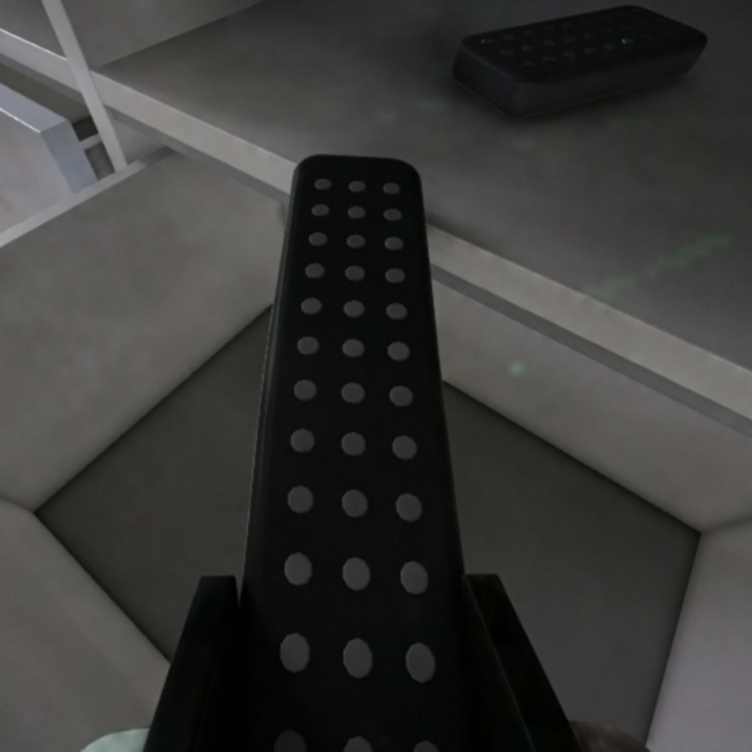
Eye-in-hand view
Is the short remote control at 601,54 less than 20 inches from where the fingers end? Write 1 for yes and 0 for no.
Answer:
1
